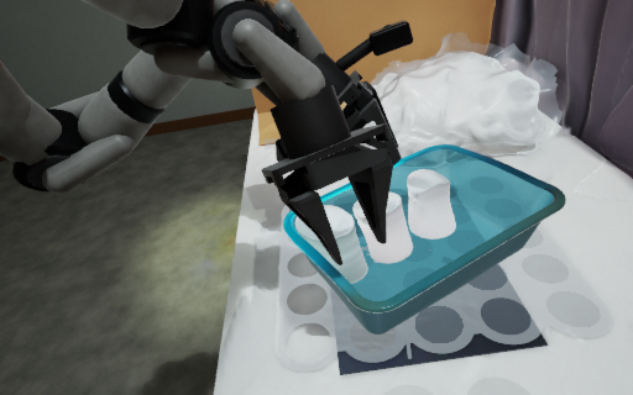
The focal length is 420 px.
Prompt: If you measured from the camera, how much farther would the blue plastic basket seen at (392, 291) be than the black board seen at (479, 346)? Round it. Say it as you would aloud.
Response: seven centimetres

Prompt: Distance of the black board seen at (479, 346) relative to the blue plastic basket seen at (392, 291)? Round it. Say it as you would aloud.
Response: eleven centimetres

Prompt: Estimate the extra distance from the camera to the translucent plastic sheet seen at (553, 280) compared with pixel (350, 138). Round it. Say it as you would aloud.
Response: fifteen centimetres

